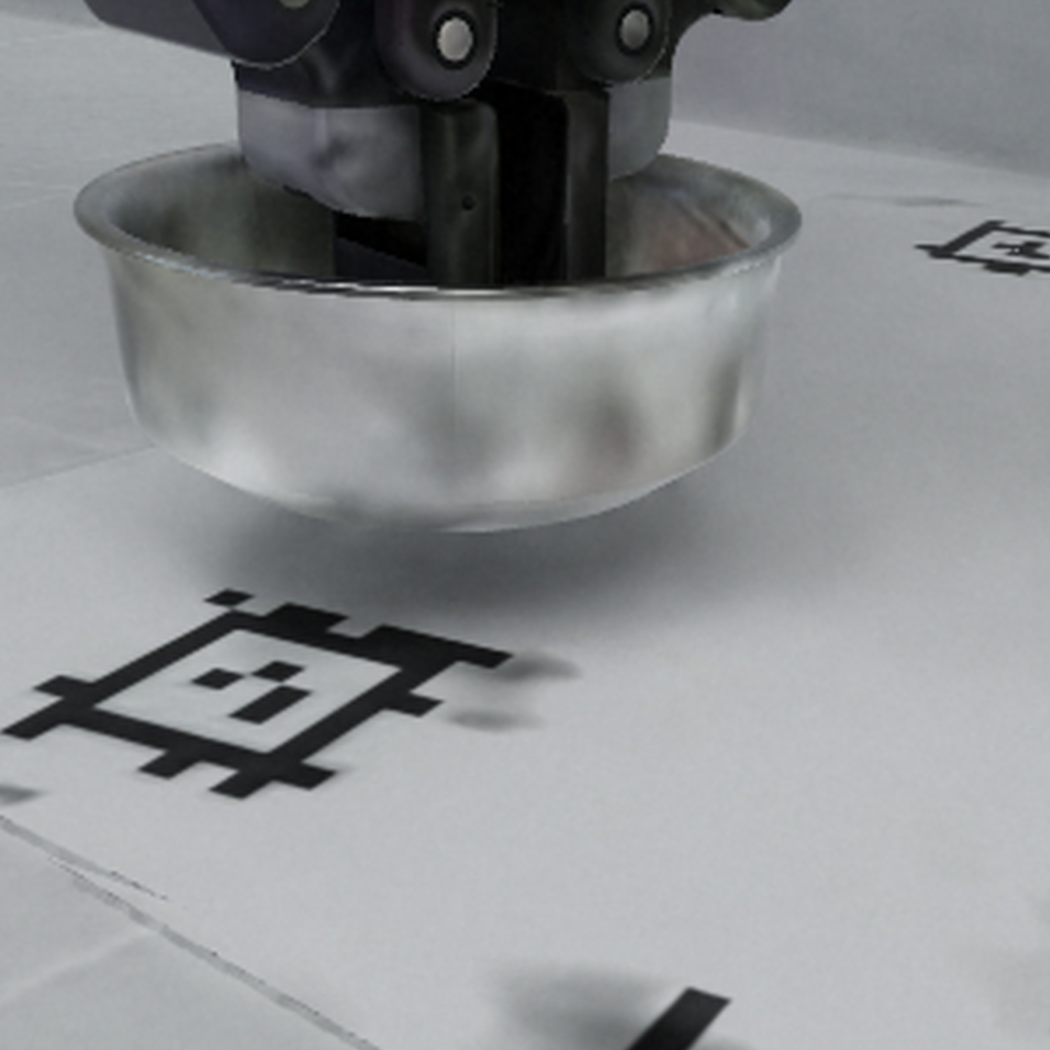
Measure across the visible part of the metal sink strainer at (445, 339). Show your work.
Real size ≈ 6.7 cm
Opposite edges: (115, 329), (766, 350)
Size in pixels = √((766 − 115)² + (350 − 329)²) = 651 px
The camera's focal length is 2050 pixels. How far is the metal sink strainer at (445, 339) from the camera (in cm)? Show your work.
Distance from the camera = focal length × real size / size in pixels = 2050 × 6.7 / 651 = 21.1 cm
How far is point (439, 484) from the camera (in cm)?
20.5
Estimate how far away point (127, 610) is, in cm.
23.2
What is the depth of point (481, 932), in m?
0.172
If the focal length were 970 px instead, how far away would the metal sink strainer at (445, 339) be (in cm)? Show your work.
Distance from the camera = focal length × real size / size in pixels = 970 × 6.7 / 651 = 10.0 cm
